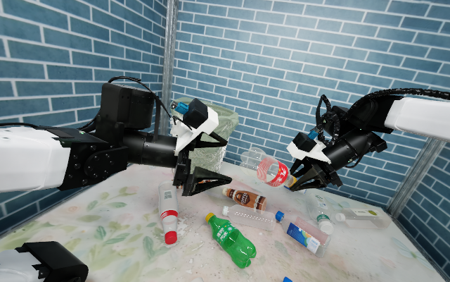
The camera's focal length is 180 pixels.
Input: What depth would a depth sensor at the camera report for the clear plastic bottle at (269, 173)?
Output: 35.8 centimetres
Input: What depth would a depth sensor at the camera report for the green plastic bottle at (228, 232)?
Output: 45.2 centimetres
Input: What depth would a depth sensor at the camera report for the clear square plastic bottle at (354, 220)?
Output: 62.5 centimetres
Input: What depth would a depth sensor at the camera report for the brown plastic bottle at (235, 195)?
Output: 63.9 centimetres
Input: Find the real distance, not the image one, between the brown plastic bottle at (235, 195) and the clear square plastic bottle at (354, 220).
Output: 42.4 centimetres
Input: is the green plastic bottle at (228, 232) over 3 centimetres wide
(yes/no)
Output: yes
